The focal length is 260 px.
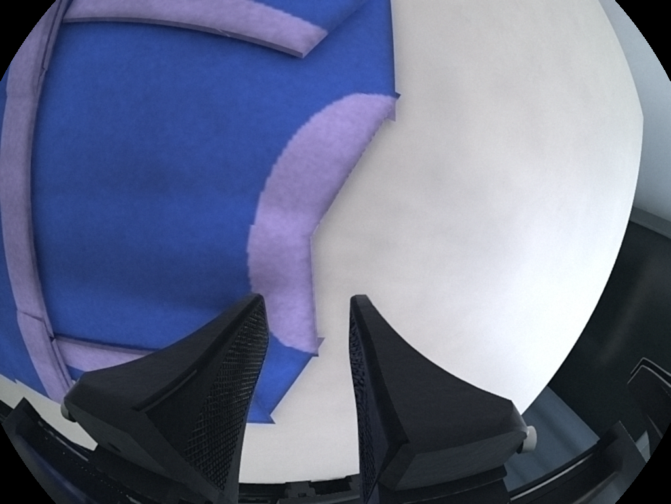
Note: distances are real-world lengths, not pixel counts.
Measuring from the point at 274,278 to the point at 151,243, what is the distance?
0.177 ft

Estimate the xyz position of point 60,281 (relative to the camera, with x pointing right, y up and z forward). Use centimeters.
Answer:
(-13.3, -1.4, 7.4)

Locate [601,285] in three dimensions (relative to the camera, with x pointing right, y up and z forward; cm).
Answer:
(45.8, -5.8, 27.5)

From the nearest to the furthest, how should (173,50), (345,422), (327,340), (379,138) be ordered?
(173,50), (379,138), (327,340), (345,422)

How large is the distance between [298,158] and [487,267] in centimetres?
13.3

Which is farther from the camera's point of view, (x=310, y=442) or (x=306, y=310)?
(x=310, y=442)

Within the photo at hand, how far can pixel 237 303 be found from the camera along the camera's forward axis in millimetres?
81

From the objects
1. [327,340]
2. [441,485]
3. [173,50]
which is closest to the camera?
[441,485]

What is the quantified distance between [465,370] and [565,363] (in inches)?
39.88

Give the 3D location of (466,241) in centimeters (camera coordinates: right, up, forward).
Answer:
(7.4, 0.6, 13.3)

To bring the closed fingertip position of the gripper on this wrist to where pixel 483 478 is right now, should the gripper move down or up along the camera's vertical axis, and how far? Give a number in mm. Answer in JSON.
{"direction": "down", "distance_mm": 16}

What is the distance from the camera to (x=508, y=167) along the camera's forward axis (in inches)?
4.88

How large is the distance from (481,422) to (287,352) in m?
0.11

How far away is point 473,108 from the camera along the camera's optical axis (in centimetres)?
10.5

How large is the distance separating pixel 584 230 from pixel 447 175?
0.728ft

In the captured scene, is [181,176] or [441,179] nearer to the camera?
[181,176]

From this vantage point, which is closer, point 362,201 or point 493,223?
point 362,201

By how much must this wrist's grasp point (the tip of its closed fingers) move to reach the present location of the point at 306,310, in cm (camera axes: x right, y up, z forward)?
(-0.2, -0.2, 1.9)

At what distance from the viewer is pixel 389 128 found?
0.326 feet

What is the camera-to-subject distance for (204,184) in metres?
0.08

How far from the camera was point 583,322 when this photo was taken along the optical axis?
0.30 metres

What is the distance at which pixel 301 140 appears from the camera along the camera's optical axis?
8.8cm

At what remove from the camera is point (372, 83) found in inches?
3.36

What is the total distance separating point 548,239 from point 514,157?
0.09 meters

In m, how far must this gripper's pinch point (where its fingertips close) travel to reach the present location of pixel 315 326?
0.03

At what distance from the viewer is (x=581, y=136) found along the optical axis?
0.14 m

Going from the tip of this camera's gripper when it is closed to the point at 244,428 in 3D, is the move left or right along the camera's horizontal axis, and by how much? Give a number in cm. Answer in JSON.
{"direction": "left", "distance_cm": 1.8}
